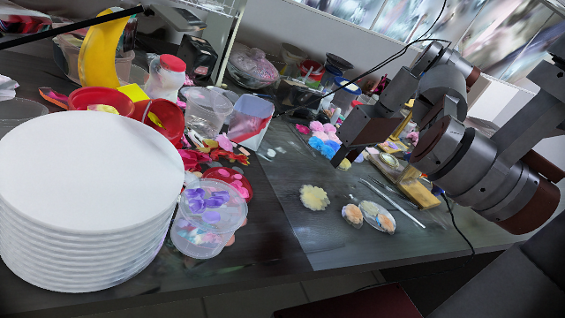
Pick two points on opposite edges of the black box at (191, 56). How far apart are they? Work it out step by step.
Physical span ≈ 11.1 cm
Opposite edges: (177, 52), (215, 65)
Span in the image = sqrt((215 - 177)^2 + (65 - 52)^2) = 40 px
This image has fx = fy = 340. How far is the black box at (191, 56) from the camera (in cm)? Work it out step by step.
Depth = focal length * physical span / span in the image = 340 * 11.1 / 40 = 94.3 cm
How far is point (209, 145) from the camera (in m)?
0.712
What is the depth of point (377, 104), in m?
0.719
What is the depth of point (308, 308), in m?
1.050
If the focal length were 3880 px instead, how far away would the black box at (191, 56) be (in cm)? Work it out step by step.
Depth = focal length * physical span / span in the image = 3880 * 11.1 / 40 = 1076.7 cm
